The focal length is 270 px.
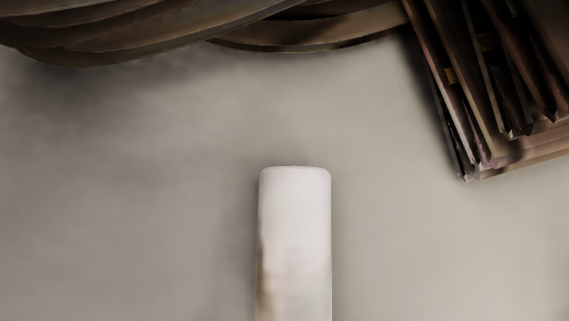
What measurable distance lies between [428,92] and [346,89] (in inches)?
1.95

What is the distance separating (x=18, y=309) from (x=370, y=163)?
0.203 meters

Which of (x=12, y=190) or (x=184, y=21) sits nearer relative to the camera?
(x=184, y=21)

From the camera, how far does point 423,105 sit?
0.157m

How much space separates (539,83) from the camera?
10.3cm

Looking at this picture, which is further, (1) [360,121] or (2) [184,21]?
(1) [360,121]

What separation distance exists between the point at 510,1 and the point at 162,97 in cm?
17.9

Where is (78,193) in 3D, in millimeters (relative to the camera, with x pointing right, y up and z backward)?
(-115, -18, -159)

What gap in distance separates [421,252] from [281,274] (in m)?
0.082

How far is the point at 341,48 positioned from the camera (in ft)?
0.540

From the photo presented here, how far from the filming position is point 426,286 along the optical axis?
0.141 metres

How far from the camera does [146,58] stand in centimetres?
17.0

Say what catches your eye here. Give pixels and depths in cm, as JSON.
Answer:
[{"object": "white cylinder", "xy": [296, 237], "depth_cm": 11.4}]

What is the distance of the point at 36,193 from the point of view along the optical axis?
16.0cm

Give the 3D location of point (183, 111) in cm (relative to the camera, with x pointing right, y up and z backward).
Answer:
(-5.9, 2.9, -16.3)

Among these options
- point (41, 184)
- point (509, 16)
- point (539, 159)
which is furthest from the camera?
point (41, 184)

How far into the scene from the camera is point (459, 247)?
0.143 meters

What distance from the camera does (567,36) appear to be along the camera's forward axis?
0.313 feet
